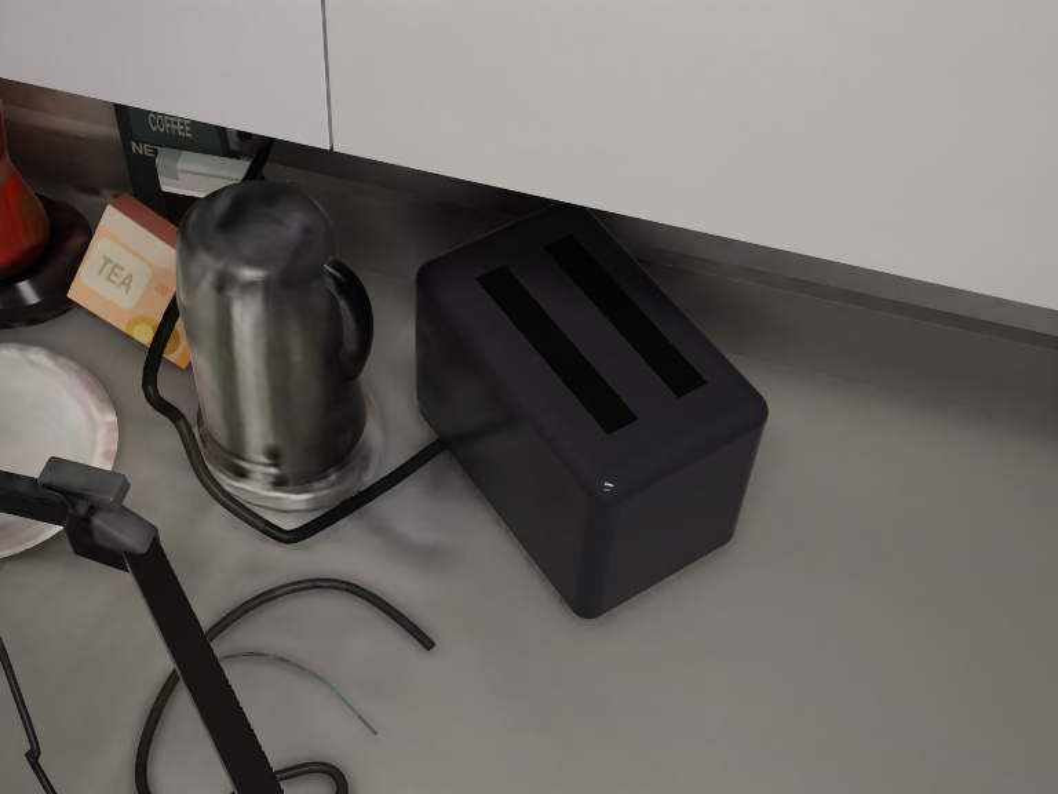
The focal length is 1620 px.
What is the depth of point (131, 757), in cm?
122.1
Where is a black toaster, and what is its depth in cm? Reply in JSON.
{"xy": [655, 447], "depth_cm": 118.2}
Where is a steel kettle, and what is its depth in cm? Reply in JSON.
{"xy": [280, 319], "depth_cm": 120.3}
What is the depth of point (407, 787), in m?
1.218
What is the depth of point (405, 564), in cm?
133.8
